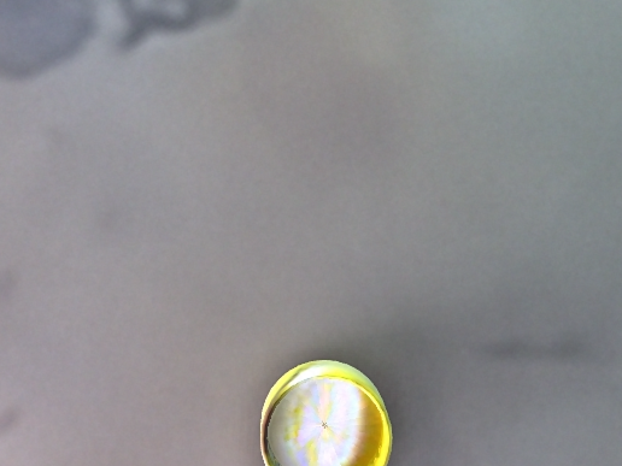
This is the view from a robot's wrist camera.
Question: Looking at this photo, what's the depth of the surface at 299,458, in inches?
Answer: 6.9 in

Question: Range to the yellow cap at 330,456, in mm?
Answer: 176 mm

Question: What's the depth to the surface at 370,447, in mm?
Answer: 177 mm

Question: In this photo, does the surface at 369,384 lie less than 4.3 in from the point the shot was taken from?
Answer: no

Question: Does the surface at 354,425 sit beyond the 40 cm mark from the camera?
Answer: no

